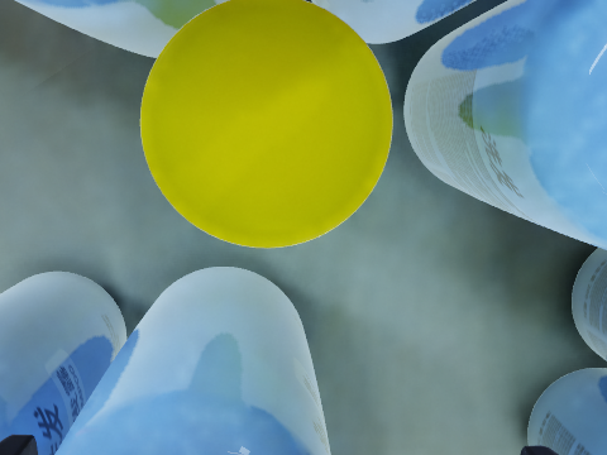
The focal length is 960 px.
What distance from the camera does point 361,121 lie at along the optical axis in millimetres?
152

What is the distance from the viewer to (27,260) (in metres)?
0.343

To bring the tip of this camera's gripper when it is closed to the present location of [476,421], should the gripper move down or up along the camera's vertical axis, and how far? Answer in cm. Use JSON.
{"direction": "down", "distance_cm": 4.1}

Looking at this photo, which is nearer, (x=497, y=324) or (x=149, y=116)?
(x=149, y=116)

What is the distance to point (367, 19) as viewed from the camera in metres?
0.264

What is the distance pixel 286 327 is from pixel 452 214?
10.0 centimetres

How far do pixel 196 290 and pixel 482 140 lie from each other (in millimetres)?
112

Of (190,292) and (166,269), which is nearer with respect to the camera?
(190,292)

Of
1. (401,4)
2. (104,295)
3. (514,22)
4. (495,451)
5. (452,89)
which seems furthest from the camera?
(495,451)

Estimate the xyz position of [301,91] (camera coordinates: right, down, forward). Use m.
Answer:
(0.000, -0.021, 0.150)

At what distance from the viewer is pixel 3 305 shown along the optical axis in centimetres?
27.3

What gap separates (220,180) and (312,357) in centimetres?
20.7

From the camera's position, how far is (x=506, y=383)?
35.4 centimetres

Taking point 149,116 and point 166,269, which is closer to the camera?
point 149,116

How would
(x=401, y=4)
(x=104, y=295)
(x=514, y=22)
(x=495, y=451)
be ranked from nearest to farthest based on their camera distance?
(x=514, y=22)
(x=401, y=4)
(x=104, y=295)
(x=495, y=451)

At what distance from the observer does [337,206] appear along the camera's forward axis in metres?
0.153

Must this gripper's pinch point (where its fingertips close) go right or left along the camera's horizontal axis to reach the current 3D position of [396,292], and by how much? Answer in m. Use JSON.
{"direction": "right", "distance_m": 0.037}

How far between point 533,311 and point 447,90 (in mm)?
132

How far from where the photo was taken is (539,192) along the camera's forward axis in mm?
181

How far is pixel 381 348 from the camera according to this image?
35.1 centimetres

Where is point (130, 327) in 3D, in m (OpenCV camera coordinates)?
(-0.063, 0.037, 0.347)

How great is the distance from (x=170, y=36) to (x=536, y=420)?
0.635 feet

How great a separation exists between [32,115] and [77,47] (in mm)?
29

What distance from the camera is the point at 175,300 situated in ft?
0.916

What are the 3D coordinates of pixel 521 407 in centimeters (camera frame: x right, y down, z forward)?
(8.0, 6.6, 35.5)

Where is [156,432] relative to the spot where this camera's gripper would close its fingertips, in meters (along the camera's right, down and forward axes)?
(-0.023, 0.006, 0.055)

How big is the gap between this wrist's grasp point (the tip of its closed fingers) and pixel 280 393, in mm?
85
